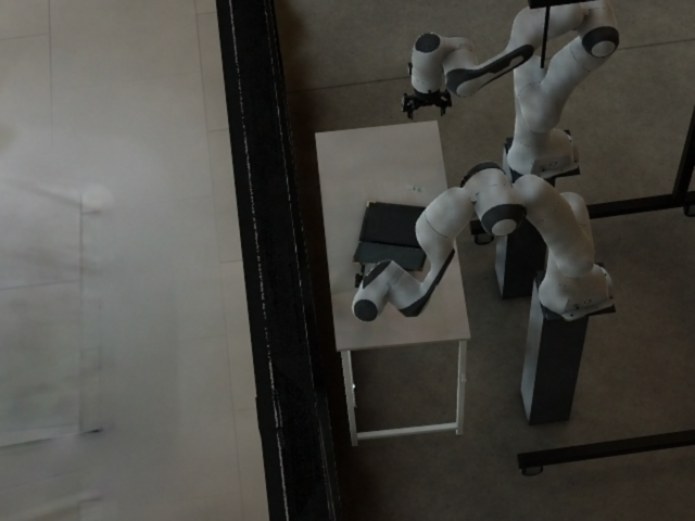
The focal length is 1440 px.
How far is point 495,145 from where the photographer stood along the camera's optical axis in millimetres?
5527

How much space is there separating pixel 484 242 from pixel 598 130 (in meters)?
0.685

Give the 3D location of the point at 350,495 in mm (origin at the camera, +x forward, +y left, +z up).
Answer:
(4819, -9, -787)

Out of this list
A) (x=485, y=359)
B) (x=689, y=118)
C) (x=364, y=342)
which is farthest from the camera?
(x=689, y=118)

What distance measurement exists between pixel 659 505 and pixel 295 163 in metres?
1.875

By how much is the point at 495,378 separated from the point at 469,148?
3.235 ft

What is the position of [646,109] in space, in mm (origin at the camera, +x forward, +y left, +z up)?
(5581, -1159, 587)

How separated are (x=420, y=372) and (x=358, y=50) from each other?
1.471 m

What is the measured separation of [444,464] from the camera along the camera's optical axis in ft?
15.946

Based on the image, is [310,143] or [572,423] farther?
[310,143]

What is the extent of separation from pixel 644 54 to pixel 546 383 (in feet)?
5.598

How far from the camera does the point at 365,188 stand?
4568 mm

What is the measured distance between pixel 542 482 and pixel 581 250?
117.7 centimetres

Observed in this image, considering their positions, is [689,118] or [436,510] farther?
[689,118]

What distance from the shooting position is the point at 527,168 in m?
4.484

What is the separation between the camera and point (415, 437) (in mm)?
4915

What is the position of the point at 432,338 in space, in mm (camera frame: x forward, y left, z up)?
(4279, -253, -231)

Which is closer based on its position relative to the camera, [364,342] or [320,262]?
[364,342]

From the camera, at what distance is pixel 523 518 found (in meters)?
4.747

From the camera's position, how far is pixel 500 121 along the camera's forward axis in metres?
5.587

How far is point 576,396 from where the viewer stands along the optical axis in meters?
4.965

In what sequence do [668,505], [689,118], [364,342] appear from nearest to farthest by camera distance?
[364,342]
[668,505]
[689,118]

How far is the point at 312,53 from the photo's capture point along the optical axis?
5.807 meters
